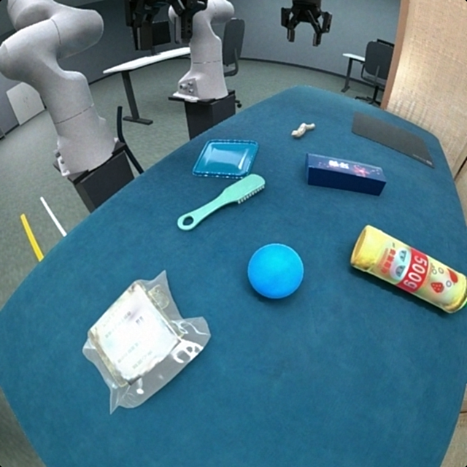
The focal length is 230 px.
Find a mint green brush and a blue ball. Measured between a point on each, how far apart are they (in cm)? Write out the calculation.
Mint green brush: at (239, 187), depth ≈ 37.5 cm
Blue ball: at (266, 265), depth ≈ 23.2 cm
Gap across the image ≈ 11.2 cm
Depth gap = 37.5 - 23.2 = 14.3 cm
Total distance = sqrt(gap across the image^2 + depth gap^2) = sqrt(11.2^2 + 14.3^2) = 18.2 cm
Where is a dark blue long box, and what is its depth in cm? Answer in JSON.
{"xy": [317, 174], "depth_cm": 38.0}
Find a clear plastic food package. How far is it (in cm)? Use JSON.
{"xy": [136, 337], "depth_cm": 20.1}
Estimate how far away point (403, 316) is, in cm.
23.6
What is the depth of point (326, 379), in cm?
20.1
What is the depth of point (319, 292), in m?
0.270
